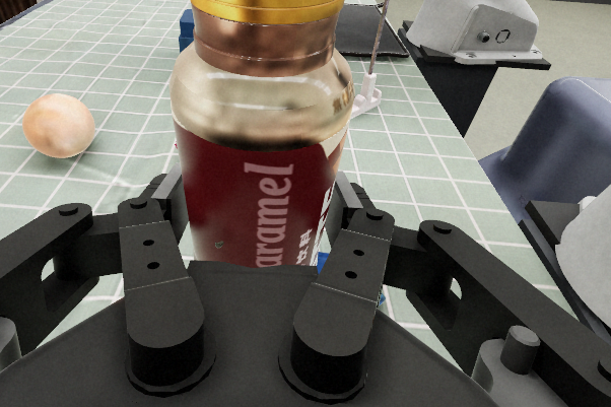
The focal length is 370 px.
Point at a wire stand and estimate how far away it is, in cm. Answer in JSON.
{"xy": [359, 107], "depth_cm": 45.1}
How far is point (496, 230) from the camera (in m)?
0.323
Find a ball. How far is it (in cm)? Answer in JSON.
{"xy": [62, 118], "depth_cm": 33.3}
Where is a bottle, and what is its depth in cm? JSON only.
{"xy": [282, 120], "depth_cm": 8.8}
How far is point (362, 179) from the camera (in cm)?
36.6
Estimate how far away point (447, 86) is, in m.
0.650
